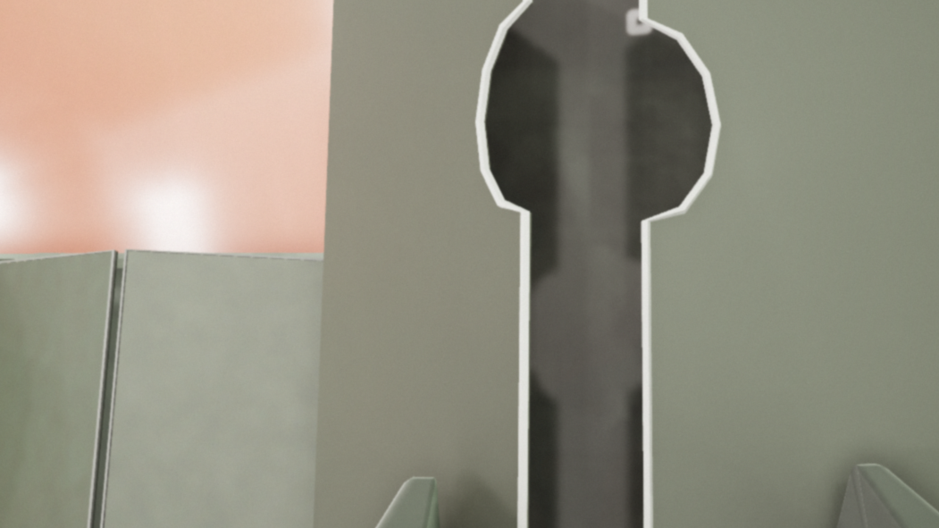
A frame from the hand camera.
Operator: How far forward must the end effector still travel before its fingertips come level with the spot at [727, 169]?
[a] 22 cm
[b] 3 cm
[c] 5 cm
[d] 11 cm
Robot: [b]
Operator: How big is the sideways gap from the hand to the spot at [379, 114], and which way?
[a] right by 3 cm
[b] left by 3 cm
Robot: [b]
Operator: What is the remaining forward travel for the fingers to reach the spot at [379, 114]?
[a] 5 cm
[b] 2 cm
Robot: [a]
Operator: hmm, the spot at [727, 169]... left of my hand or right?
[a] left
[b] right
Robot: [b]
